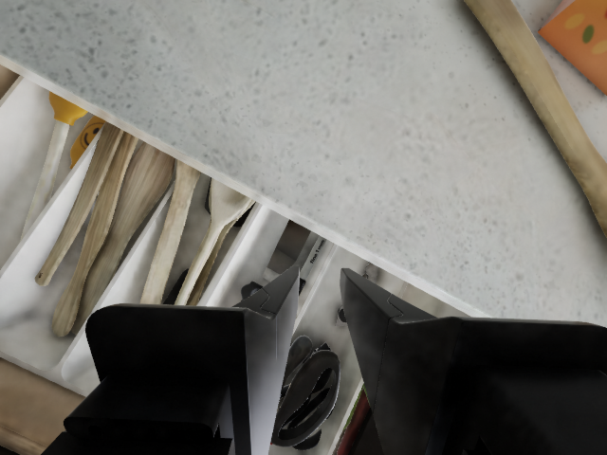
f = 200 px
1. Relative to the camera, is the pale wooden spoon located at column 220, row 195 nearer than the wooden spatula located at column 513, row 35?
No.
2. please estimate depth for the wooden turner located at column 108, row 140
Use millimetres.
210 millimetres.
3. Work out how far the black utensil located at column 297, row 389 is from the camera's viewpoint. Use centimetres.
21.1 centimetres.
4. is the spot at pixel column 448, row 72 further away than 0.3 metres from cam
No.
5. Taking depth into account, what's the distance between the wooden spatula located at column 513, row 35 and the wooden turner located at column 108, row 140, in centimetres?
34.4 centimetres.
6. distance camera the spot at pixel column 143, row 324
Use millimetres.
35 millimetres.
